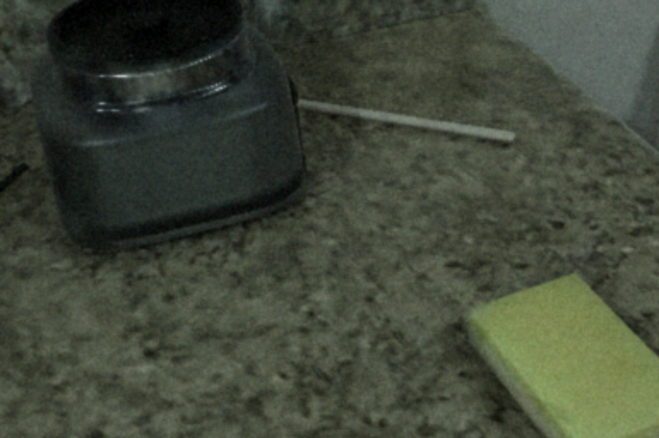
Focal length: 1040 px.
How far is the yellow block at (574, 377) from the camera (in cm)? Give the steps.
Actual size ≈ 7.1 cm
Edge pixels: (527, 415), (633, 332)
Size in pixels = √((633 − 527)² + (415 − 332)²) = 135 px
Distance from the camera = focal length × actual size ÷ size in pixels = 1040 × 7.1 ÷ 135 = 54.7 cm
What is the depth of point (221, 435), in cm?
51.7
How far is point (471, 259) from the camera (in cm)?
62.6
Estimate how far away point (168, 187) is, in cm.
63.0
